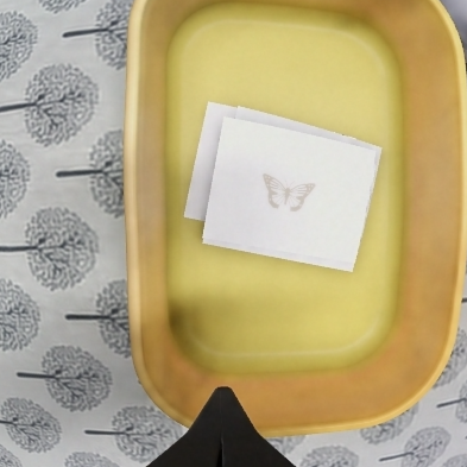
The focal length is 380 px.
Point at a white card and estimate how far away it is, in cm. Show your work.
Location: (315, 215)
Endpoints: (279, 250), (300, 131)
Size in pixels = √((300 − 279)² + (250 − 131)²) = 121 px
Actual size ≈ 6.8 cm
Distance = focal length × actual size ÷ size in pixels = 380 × 6.8 ÷ 121 = 21.4 cm
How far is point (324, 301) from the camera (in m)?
0.230
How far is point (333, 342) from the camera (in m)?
0.234
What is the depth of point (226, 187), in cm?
20.6
